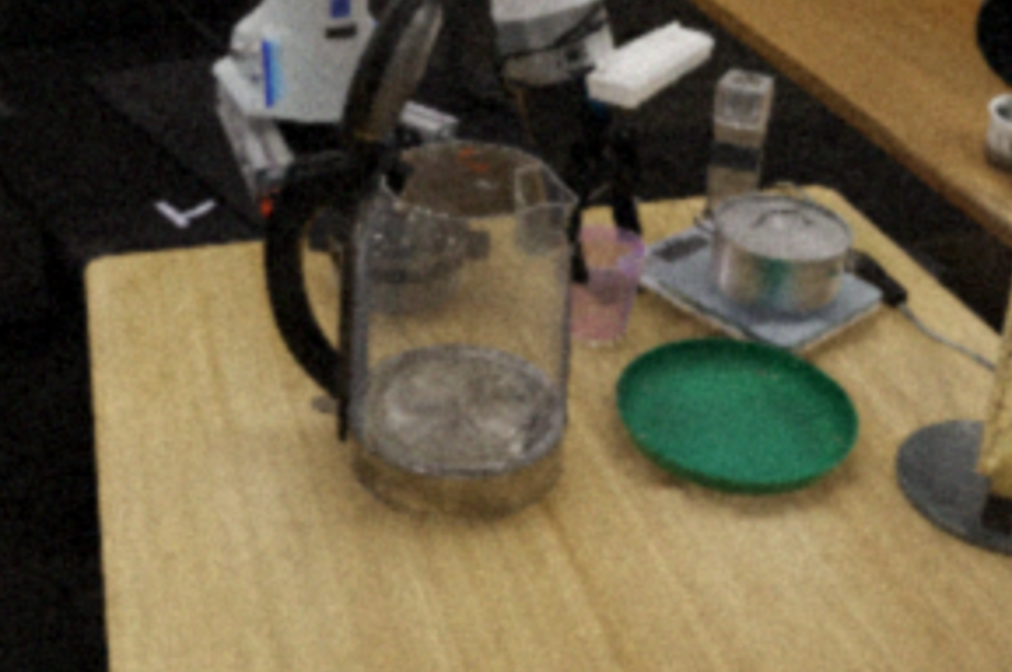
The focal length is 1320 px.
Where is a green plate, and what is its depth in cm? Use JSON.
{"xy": [702, 393], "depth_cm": 105.2}
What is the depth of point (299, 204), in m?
0.891
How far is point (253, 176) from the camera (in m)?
1.402
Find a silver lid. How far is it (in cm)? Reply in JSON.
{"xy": [754, 225], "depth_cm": 113.4}
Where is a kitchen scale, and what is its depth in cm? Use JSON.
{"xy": [688, 278], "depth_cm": 116.9}
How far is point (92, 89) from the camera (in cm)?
166.0
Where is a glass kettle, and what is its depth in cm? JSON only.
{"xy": [449, 414], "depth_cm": 86.2}
